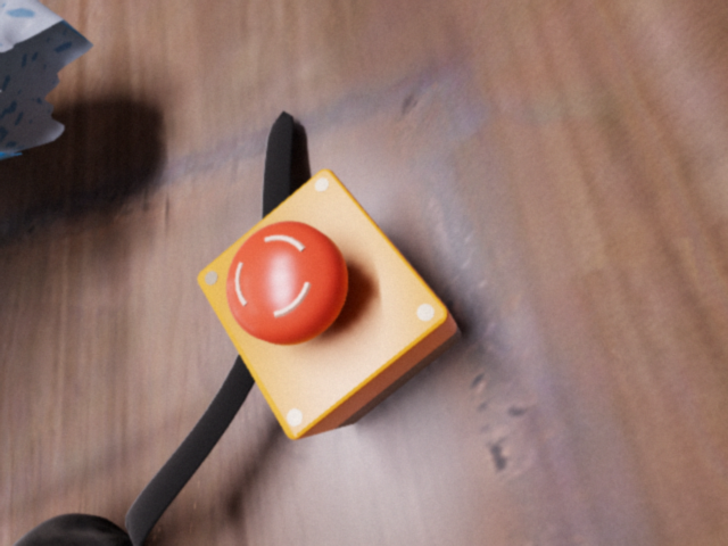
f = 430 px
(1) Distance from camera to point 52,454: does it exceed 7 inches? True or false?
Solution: True.
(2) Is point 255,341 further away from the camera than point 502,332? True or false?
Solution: False.
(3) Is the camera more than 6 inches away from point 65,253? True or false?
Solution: True.
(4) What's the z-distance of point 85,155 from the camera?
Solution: 11.9 inches.
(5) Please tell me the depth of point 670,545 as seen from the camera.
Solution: 6.4 inches.
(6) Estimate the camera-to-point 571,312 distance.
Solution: 7.5 inches.
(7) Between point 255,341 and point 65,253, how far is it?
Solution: 8.1 inches.
